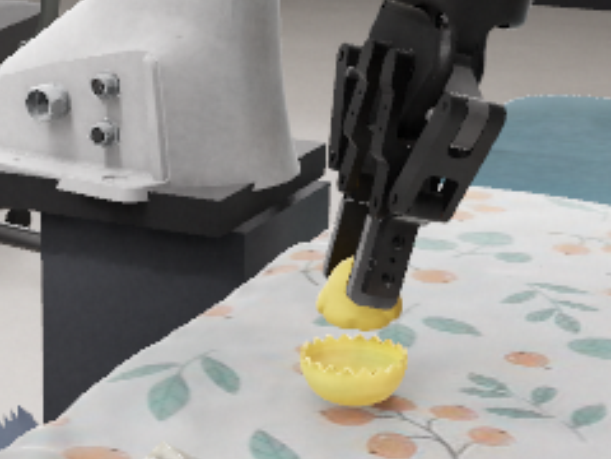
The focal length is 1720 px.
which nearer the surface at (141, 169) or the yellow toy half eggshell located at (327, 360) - The yellow toy half eggshell located at (327, 360)
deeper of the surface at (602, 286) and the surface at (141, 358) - The surface at (602, 286)
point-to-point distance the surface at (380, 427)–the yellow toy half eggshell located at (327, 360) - 5.7 centimetres
